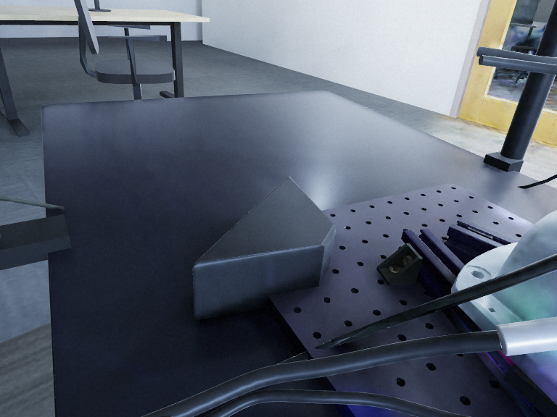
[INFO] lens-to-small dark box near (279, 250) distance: 27.5cm
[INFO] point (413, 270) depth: 30.9cm
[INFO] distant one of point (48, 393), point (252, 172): point (48, 393)
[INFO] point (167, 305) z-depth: 29.3cm
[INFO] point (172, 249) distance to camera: 35.4cm
